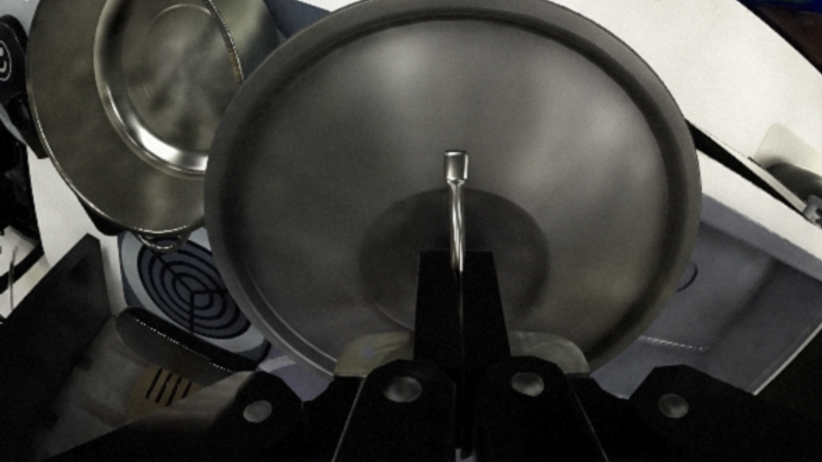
Q: Ignoring left-right and up-down, how far ahead of the fingers along the tool axis is the silver metal pot near (123,71)? I need it in mm. Reply in plain English.
A: The approach depth from the fingertips to the silver metal pot near (123,71) is about 100 mm.
Q: Shift the hand to face the silver metal pot near (123,71): how much over and up or down? I need it in mm. Reply in plain English.
A: Relative to where the gripper currently aims, the silver metal pot near (123,71) lies 170 mm to the left and 54 mm up.
